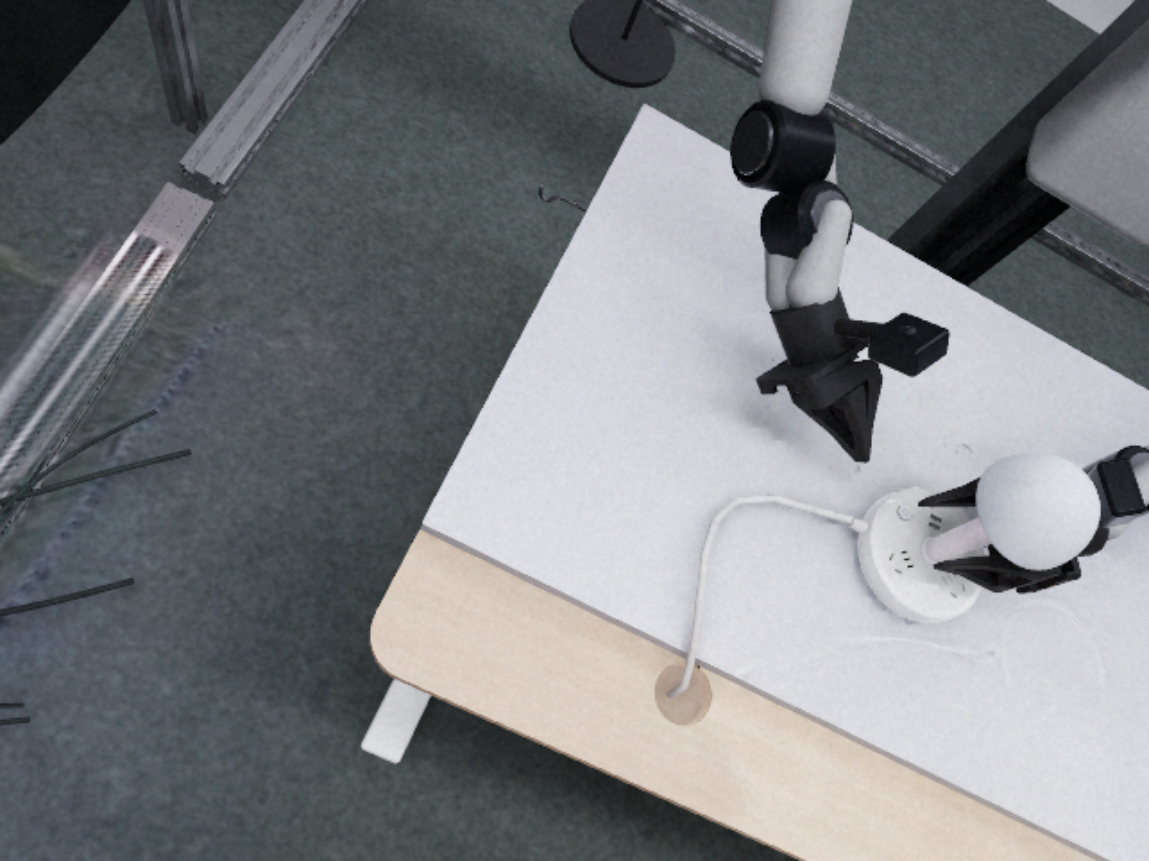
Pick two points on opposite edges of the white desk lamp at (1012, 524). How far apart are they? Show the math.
Physical size ≈ 20.1 cm
Edge pixels: (864, 574), (1098, 496)
Size in pixels = sqrt((1098 - 864)^2 + (574 - 496)^2) = 247 px
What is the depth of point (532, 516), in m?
0.703
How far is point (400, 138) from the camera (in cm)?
153.8
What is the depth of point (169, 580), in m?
1.182
